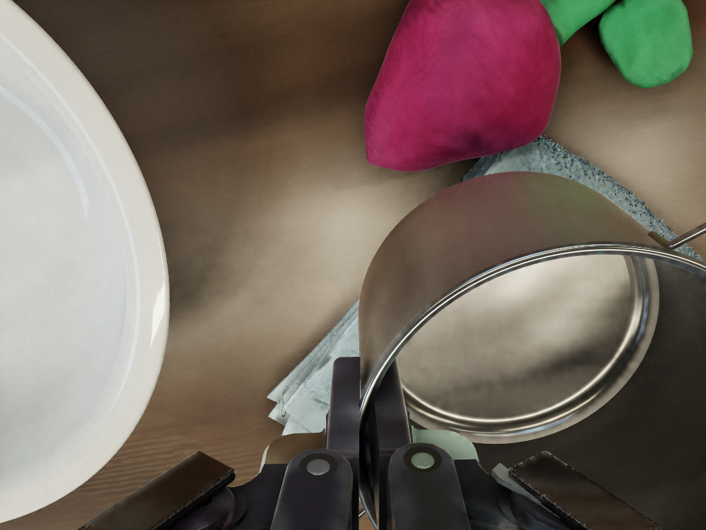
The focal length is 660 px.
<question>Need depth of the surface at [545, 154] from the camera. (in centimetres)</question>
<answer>Depth: 23.9 cm.</answer>
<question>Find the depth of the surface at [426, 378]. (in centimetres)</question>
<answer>21.2 cm or so.</answer>
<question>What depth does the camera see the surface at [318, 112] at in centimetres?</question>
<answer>25.4 cm, roughly.</answer>
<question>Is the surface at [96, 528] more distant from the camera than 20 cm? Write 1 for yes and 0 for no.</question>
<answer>0</answer>
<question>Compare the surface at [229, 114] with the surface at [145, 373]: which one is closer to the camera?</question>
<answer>The surface at [145, 373] is nearer.</answer>
